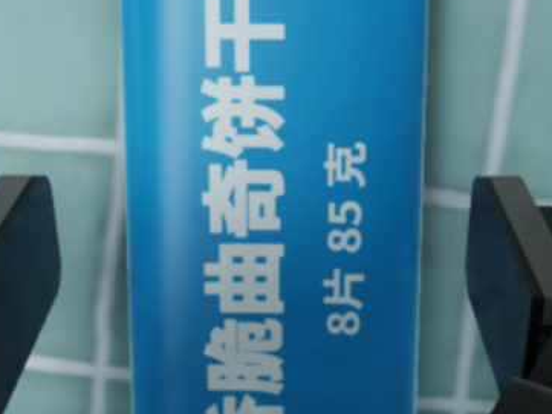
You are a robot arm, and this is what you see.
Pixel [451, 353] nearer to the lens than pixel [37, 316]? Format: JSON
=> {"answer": false}
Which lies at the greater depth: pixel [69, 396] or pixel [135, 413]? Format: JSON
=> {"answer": "pixel [69, 396]"}
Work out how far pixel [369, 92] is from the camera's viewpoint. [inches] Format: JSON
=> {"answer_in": 5.7}
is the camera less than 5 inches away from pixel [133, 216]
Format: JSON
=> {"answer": false}
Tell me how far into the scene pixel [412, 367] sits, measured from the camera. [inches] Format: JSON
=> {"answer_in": 6.3}
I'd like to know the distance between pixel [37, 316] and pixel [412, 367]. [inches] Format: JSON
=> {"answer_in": 2.6}
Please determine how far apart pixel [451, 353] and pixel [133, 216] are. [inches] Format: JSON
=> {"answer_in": 3.2}
